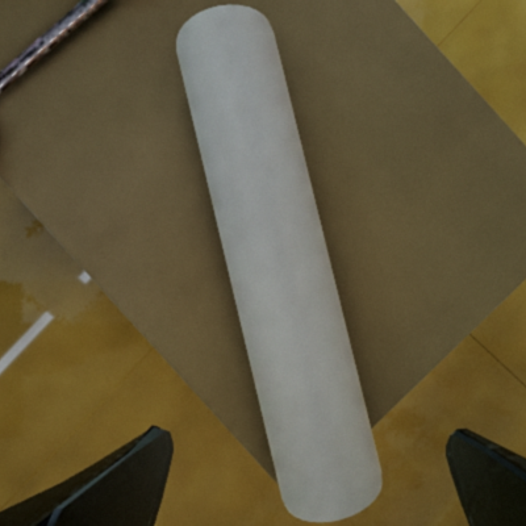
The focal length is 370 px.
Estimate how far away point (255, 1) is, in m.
0.268
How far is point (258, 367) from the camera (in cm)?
20.9
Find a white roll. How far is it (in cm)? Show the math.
Pixel: (312, 456)
Edge pixels: (218, 5), (339, 519)
Span in pixels = sqrt((339 - 218)**2 + (519 - 5)**2) = 528 px
True span ~ 28.3 cm
Depth = focal length * true span / span in pixels = 370 * 28.3 / 528 = 19.8 cm
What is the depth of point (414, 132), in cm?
27.0
